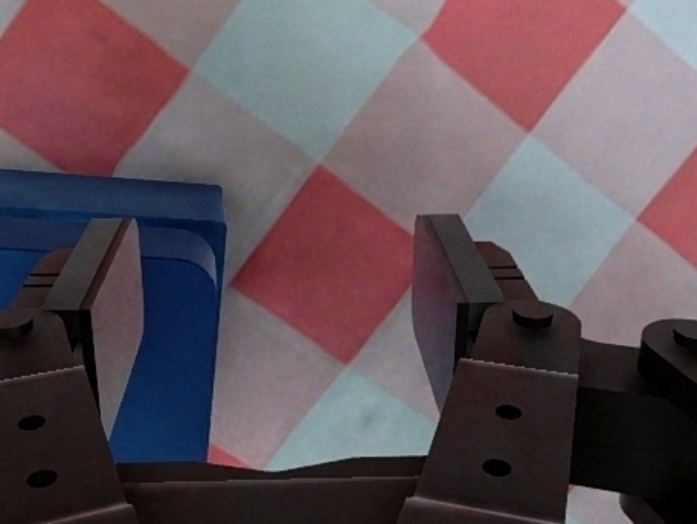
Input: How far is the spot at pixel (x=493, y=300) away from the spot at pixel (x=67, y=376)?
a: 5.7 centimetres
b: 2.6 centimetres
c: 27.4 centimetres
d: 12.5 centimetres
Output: a
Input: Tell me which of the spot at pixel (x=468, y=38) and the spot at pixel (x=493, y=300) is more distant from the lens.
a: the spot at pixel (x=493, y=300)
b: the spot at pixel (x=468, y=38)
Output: b
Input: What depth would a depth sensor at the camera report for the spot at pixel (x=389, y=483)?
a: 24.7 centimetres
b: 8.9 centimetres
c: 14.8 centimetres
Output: b
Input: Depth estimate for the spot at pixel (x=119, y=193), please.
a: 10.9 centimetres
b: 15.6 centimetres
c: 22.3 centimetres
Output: c
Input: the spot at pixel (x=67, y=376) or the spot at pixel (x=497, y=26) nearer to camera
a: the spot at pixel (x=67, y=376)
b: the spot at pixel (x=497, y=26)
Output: a
